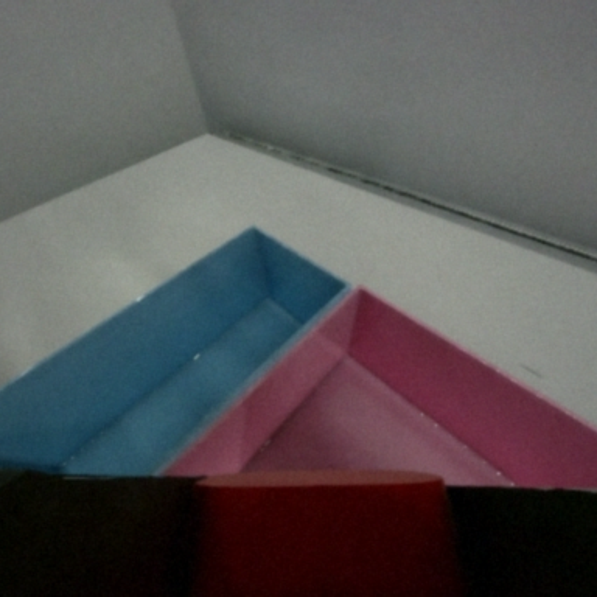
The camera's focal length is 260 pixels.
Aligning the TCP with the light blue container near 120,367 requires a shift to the left.
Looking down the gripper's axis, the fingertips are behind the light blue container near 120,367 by 6.7cm.
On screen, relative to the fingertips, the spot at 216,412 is higher.
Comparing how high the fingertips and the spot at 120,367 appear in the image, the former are lower.
